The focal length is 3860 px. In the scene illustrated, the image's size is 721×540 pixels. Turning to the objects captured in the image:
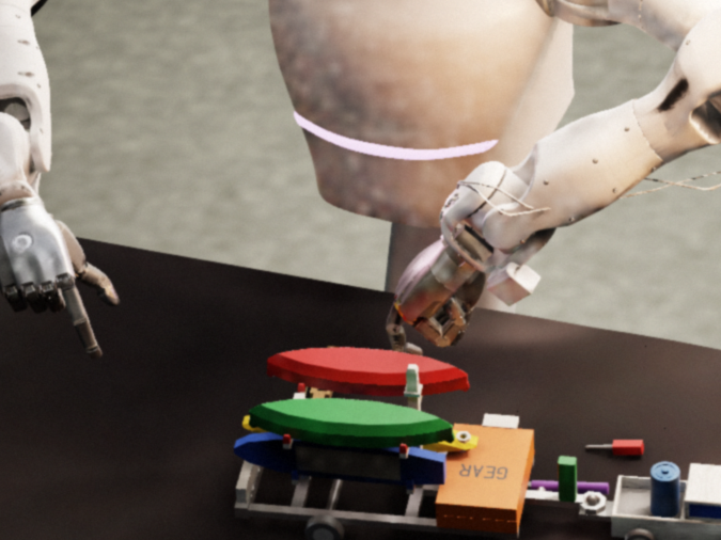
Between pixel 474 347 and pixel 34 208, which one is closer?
pixel 34 208

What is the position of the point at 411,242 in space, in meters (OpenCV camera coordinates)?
(0.064, -0.034, 4.821)

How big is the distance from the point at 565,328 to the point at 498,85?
36.4cm

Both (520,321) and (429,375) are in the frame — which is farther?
(520,321)

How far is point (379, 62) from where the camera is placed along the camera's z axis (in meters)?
4.45

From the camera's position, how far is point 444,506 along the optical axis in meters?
4.34

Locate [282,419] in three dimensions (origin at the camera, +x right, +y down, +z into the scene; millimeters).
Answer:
(-87, 167, 4305)

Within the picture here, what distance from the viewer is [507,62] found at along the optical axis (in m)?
4.46

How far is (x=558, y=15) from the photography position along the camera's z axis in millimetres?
4491

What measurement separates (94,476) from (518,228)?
0.60 meters

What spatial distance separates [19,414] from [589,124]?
2.605ft

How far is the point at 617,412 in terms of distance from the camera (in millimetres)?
4553

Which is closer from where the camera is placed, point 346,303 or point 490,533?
point 490,533

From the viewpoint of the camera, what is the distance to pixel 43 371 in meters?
4.66

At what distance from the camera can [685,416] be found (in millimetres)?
4542

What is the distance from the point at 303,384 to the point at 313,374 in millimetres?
17

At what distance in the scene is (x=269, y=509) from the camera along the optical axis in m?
4.39
